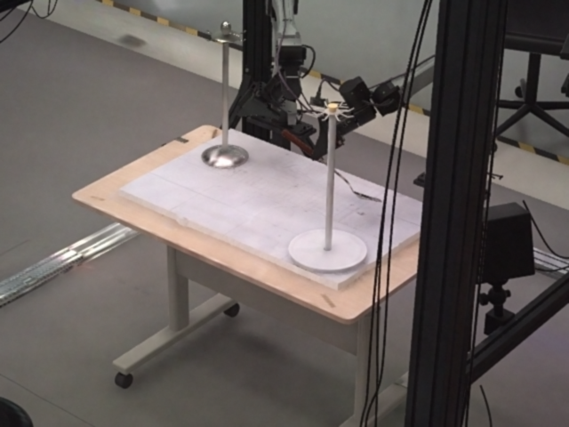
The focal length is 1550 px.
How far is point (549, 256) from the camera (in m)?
5.308
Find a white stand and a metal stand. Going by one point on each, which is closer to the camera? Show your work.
White stand: at (343, 252), depth ≈ 409.8 cm
Metal stand: at (227, 154), depth ≈ 455.0 cm
Comparison: 409.8 < 455.0
Answer: white stand
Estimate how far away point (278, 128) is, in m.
4.699
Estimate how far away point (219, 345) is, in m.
4.868
